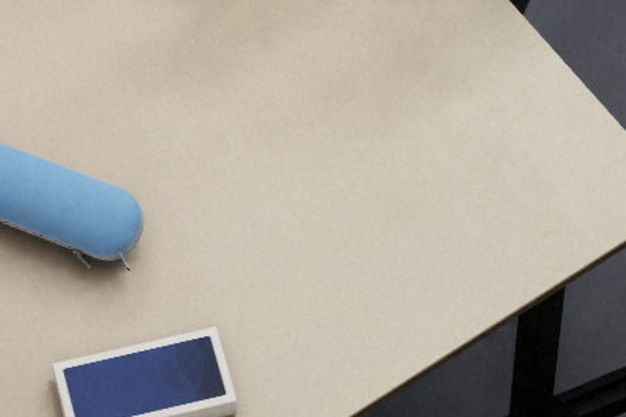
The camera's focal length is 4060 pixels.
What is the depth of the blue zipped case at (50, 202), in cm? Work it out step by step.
Real span ≈ 7.7 cm
Opposite edges: (38, 236), (64, 166)
Span in pixels = √((64 - 38)² + (236 - 166)²) = 75 px
Depth = focal length × real span / span in pixels = 4060 × 7.7 / 75 = 416.8 cm
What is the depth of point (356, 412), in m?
4.14
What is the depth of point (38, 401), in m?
4.14
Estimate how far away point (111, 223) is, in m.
4.19
